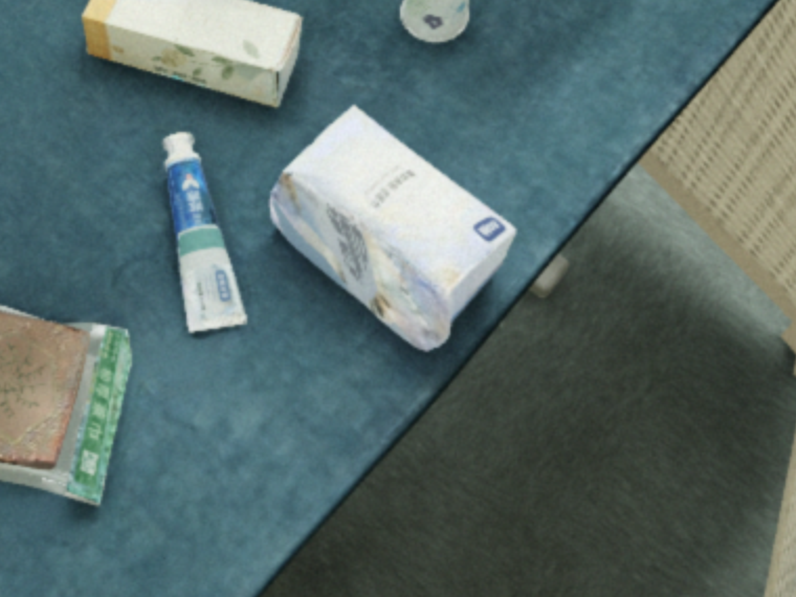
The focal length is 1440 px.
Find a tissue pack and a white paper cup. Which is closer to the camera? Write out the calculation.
Tissue pack: at (340, 214), depth ≈ 130.0 cm
White paper cup: at (443, 21), depth ≈ 149.1 cm
Comparison: 130.0 < 149.1
Closer: tissue pack
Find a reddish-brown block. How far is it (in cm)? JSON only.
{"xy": [21, 415], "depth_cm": 127.6}
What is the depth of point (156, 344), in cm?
134.0
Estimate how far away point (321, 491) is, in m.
1.279
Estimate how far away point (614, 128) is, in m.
1.474
